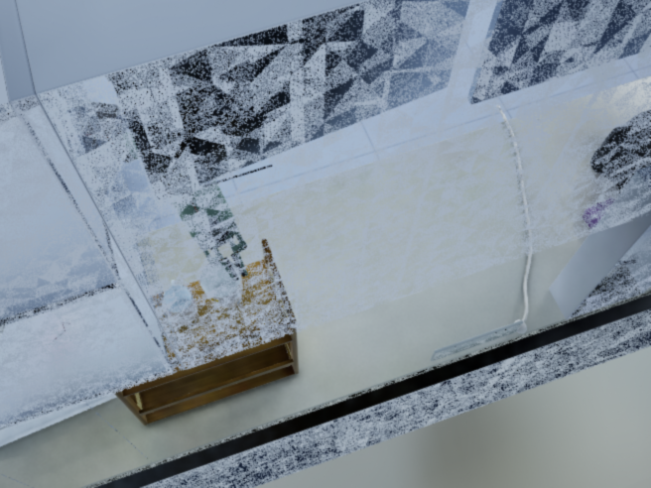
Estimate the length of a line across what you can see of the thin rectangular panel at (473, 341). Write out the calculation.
Physical size ≈ 23.5 cm
Edges: (431, 356), (521, 325)
Size in the image = √((521 − 431)² + (356 − 325)²) = 95 px
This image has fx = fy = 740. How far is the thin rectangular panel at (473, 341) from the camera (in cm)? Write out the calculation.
Depth = focal length × physical size / size in the image = 740 × 23.5 / 95 = 183.1 cm
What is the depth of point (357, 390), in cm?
179.1
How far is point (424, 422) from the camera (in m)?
2.484
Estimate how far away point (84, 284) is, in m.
0.858
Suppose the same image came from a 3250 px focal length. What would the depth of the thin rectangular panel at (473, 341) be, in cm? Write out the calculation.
Depth = focal length × physical size / size in the image = 3250 × 23.5 / 95 = 803.9 cm
